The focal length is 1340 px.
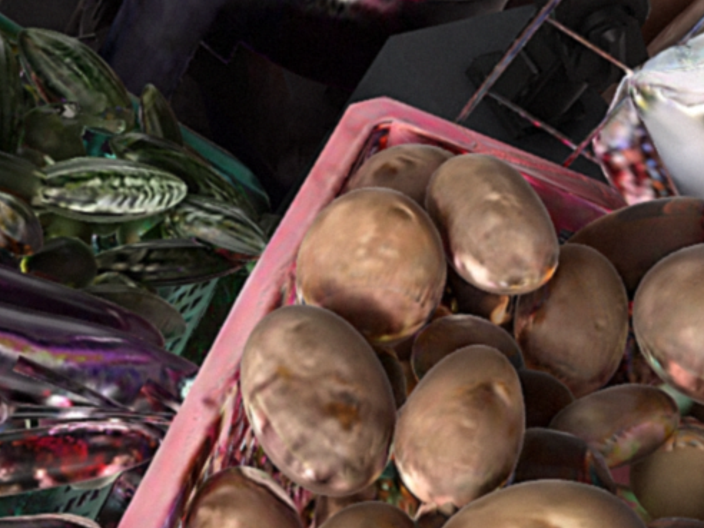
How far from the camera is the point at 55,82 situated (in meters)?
0.711

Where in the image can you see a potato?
(454, 457)

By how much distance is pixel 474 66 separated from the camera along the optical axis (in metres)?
0.879

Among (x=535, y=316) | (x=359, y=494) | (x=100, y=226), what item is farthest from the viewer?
(x=100, y=226)

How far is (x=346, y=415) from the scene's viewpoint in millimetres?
501

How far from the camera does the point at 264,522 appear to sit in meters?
0.503

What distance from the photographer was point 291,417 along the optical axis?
500mm

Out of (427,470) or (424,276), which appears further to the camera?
(424,276)

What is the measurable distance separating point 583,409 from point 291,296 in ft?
0.452

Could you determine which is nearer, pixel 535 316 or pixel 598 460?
pixel 598 460

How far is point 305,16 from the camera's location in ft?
3.248

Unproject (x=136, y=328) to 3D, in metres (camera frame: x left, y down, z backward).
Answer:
(0.099, 0.029, -0.616)

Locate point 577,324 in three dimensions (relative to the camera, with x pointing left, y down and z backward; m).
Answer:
(-0.095, 0.025, -0.566)

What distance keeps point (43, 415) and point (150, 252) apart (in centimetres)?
13.1

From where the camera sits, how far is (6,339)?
56.8 centimetres

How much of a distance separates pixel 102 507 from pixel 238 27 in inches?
19.62

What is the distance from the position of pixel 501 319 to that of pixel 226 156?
0.787ft

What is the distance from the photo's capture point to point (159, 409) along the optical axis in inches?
23.00
